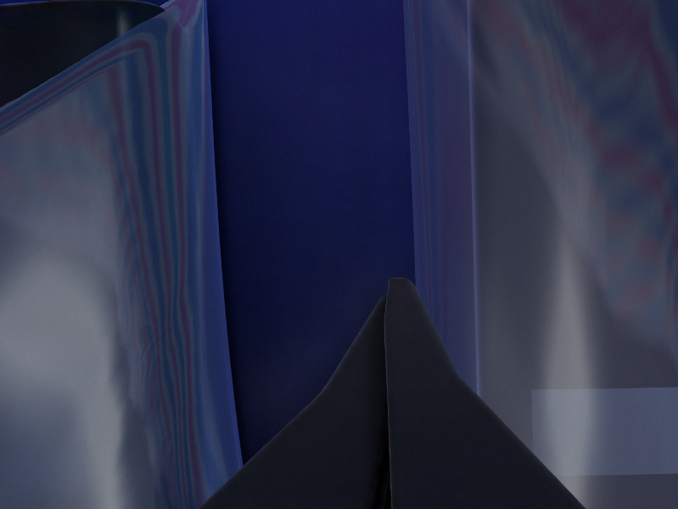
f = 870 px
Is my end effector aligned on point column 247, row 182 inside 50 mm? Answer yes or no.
Yes.
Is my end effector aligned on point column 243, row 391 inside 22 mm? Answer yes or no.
No.
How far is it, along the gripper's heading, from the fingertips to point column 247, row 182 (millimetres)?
Looks like 30 mm.
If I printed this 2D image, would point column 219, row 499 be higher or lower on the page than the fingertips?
In the 2D image, point column 219, row 499 appears lower than the fingertips.
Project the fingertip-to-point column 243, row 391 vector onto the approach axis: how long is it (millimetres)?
Roughly 5 mm.
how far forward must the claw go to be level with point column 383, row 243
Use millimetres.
22 mm ahead.
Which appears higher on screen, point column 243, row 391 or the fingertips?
The fingertips are higher in the picture.
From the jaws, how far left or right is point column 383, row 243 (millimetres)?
Maybe 3 mm to the left.
